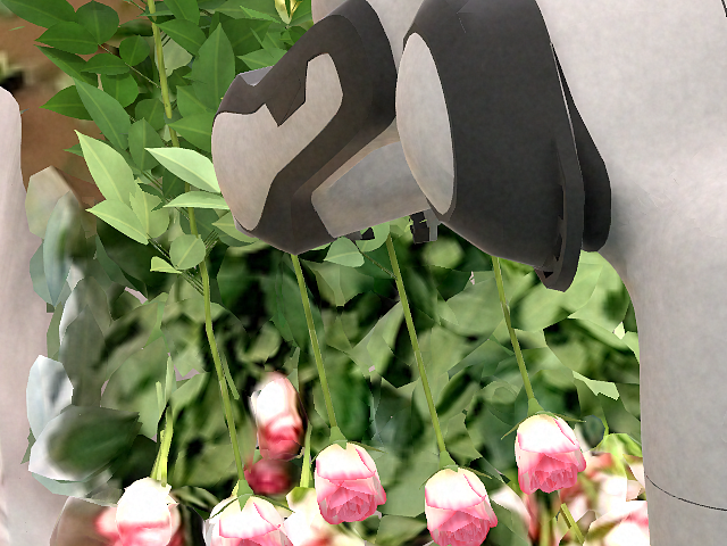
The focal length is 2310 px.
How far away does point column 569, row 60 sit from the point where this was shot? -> 0.80m
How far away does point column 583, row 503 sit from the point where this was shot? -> 1.41m
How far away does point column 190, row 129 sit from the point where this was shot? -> 1.50m
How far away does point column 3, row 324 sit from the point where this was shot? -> 1.57m
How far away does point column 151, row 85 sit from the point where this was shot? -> 1.64m
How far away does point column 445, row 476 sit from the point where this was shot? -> 1.34m
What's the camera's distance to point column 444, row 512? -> 1.33m
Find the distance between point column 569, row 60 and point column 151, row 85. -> 0.87m
